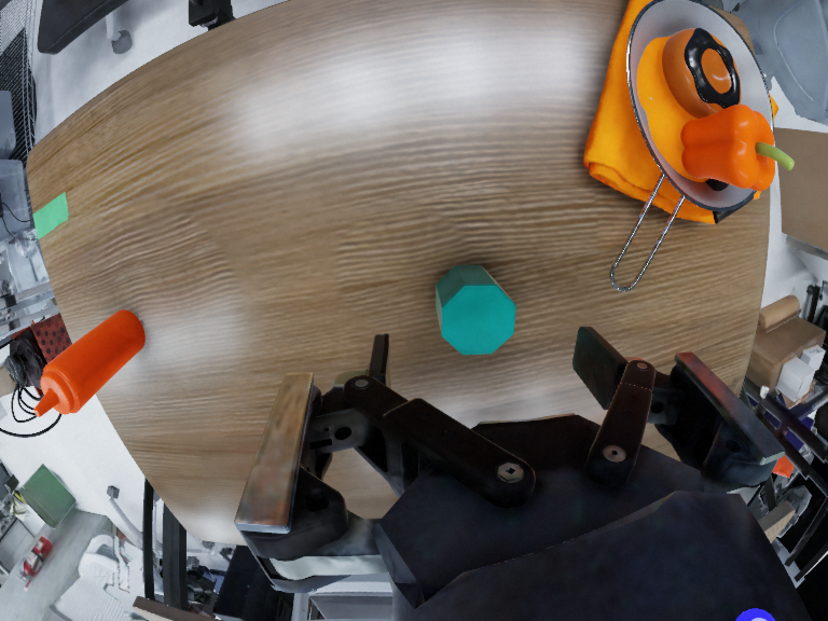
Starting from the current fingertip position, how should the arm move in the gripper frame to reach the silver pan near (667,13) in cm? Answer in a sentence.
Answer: For the tool tip to get to the silver pan, move it 11.7 cm right, 19.2 cm up and 2.2 cm forward.
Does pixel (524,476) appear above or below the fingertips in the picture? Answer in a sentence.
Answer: Pixel (524,476) appears below the fingertips in the picture.
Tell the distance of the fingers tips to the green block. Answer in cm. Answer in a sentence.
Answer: Right now, the green block is 1.2 cm from the gripper tips.
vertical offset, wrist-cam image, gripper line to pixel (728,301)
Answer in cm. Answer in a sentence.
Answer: Looking through the wrist camera, the vertical separation between the gripper's forward line and pixel (728,301) is 0.1 cm up.
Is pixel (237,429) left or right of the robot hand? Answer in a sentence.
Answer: The lateral correction needed for pixel (237,429) is to the left.
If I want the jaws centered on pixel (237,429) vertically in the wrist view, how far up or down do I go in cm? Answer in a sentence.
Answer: In the wrist view, the vertical jog that puts the tool tip in line with pixel (237,429) is 10.5 cm down.
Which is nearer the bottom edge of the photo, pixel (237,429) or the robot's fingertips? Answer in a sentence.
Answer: Pixel (237,429) is nearer the bottom of the photo than the robot's fingertips.
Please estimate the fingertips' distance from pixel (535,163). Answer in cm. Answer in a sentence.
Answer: Measured from the fingertips, pixel (535,163) is 10.5 cm away.
